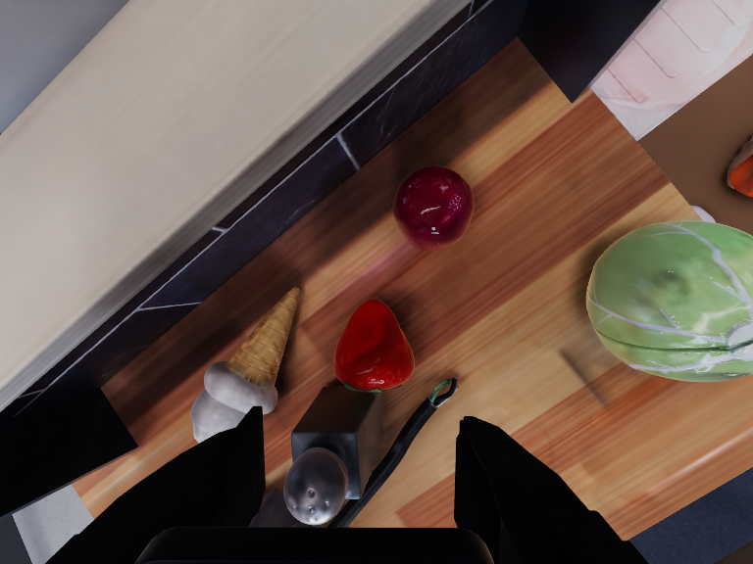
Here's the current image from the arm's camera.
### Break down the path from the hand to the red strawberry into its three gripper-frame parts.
Seen from the gripper's frame, the fingertips reach the red strawberry by moving 0.8 cm right, 1.0 cm up and 6.4 cm forward.

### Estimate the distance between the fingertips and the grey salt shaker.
The grey salt shaker sits 4.9 cm from the gripper's fingertips.

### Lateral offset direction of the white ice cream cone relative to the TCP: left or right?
In this image, the white ice cream cone sits on the gripper's left.

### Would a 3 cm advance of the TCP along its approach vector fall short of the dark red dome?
yes

